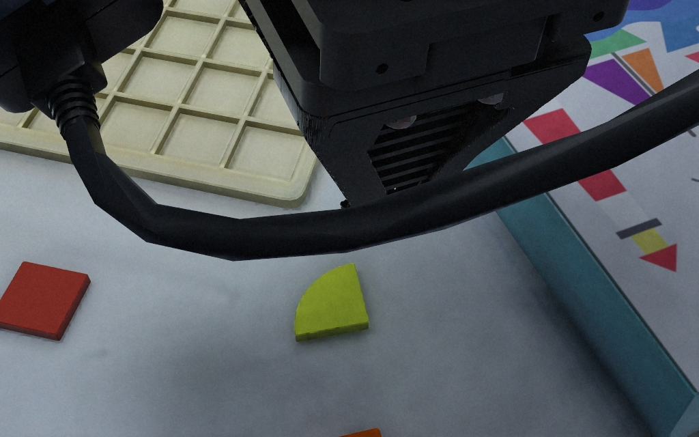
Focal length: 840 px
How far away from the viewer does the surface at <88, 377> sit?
~11.1 inches
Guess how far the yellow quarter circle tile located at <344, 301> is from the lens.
~11.5 inches
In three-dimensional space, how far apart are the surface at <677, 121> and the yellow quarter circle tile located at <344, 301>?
~7.7 inches
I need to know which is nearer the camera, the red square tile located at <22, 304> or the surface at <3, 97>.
The surface at <3, 97>
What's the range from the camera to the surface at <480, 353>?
~11.2 inches
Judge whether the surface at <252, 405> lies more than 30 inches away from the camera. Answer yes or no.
No
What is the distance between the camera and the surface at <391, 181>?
~8.5 inches
